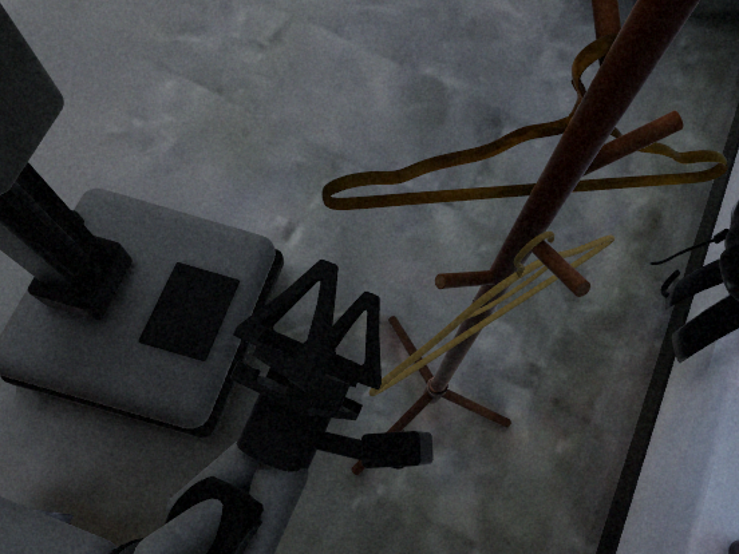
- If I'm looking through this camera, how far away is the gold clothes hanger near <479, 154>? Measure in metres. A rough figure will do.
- 0.5 m
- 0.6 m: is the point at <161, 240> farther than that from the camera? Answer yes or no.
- yes
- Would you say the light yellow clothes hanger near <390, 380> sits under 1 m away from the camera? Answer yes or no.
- yes
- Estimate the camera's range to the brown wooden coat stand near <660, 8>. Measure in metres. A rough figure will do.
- 0.3 m
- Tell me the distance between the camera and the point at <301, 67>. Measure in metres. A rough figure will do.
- 1.8 m
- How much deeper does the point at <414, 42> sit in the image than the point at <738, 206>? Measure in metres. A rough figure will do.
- 0.8 m
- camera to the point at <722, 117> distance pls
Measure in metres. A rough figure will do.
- 1.8 m
